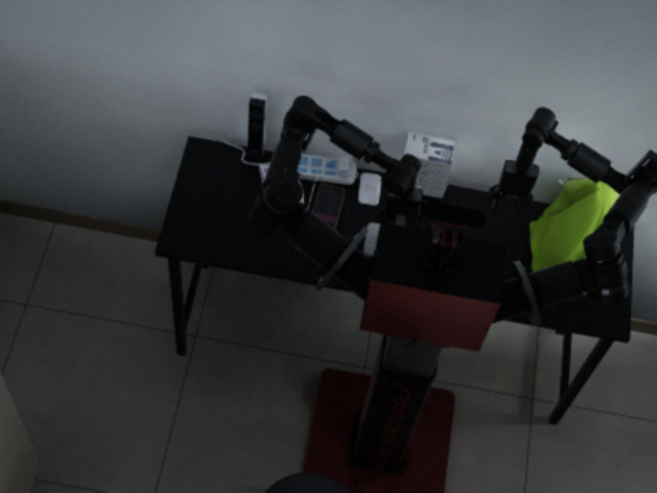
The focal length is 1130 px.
[request] Distance of the loudspeaker located at column 253, row 144 from the lens (feet)? Digits only.
[reply] 11
[request] How much distance lies between the loudspeaker located at column 253, row 144 and point column 71, row 28, point to point (feet)? Digits only.
[reply] 2
[request] Is point column 388, row 123 more than 21 feet from where the picture was taken? (Y/N)
[reply] N
